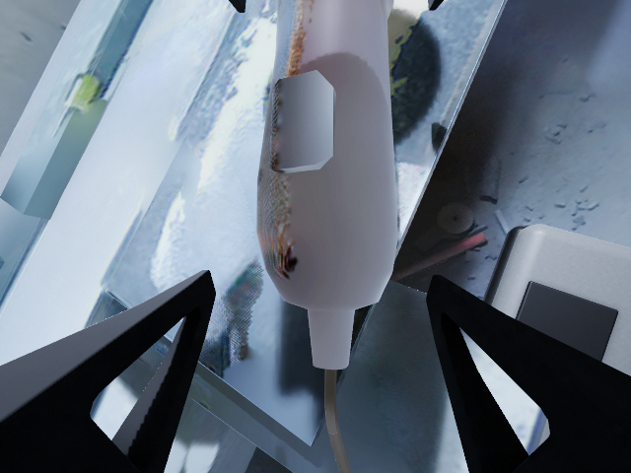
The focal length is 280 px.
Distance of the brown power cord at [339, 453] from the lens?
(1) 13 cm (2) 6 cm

(1) 13 cm

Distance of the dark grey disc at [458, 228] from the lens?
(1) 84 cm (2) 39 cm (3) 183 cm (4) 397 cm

(1) 84 cm

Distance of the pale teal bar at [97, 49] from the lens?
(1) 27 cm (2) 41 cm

(1) 27 cm

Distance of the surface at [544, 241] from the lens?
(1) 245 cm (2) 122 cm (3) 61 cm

(3) 61 cm

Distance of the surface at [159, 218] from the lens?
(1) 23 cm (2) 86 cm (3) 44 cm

(1) 23 cm

